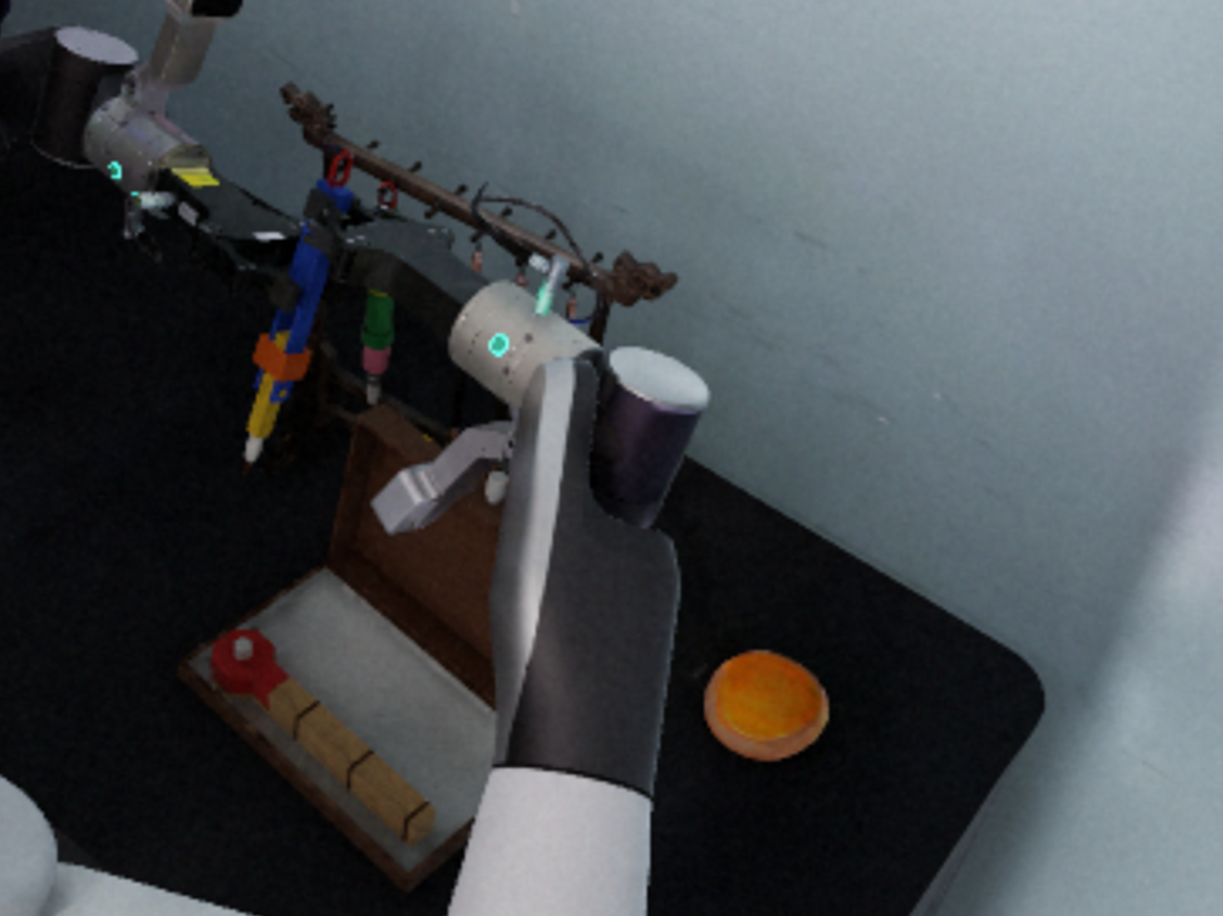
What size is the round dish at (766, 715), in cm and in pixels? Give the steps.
Physical size ≈ 9.6 cm
Edges: (711, 679), (820, 734)
Size in pixels = √((820 - 711)² + (734 - 679)²) = 122 px
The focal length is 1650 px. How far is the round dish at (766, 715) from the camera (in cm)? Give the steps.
Distance from the camera = focal length × physical size / size in pixels = 1650 × 9.6 / 122 = 129.8 cm
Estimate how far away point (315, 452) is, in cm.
150.3
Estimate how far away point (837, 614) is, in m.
1.432
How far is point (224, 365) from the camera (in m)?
1.571
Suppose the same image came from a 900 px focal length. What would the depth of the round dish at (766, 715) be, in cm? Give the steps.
Distance from the camera = focal length × physical size / size in pixels = 900 × 9.6 / 122 = 70.8 cm
